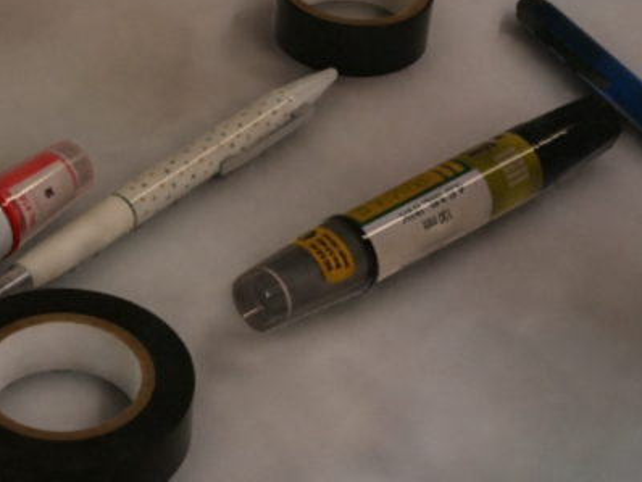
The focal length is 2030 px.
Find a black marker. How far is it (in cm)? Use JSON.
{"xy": [492, 168], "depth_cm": 53.2}
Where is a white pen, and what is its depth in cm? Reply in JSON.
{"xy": [145, 192], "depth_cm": 53.3}
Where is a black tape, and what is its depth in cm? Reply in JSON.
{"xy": [37, 345], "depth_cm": 48.5}
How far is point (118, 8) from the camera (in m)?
0.622
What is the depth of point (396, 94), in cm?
59.1
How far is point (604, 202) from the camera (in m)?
0.553
